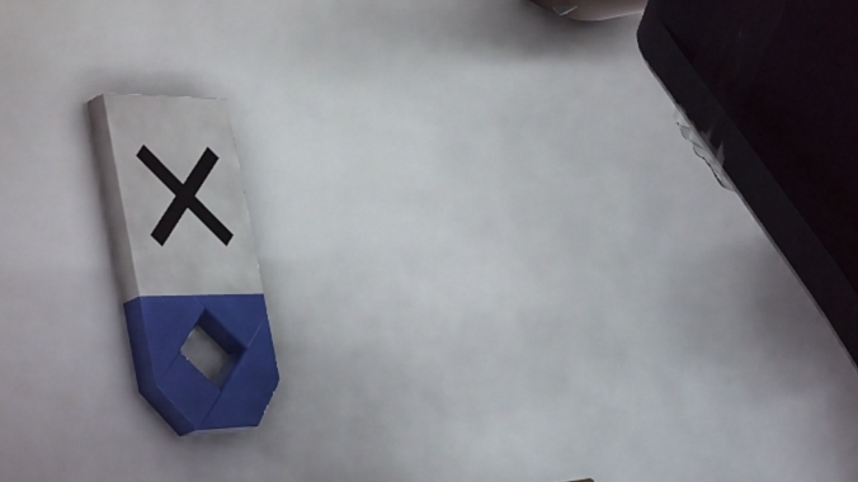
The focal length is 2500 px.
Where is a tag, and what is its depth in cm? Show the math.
Pixel: (191, 225)
Edges: (157, 95), (217, 433)
Apparent size = √((217 − 157)² + (433 − 95)²) = 343 px
Physical size ≈ 5.3 cm
Distance = focal length × physical size ÷ apparent size = 2500 × 5.3 ÷ 343 = 38.6 cm
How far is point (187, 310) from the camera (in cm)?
37.1
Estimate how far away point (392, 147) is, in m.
0.417
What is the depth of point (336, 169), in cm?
40.7
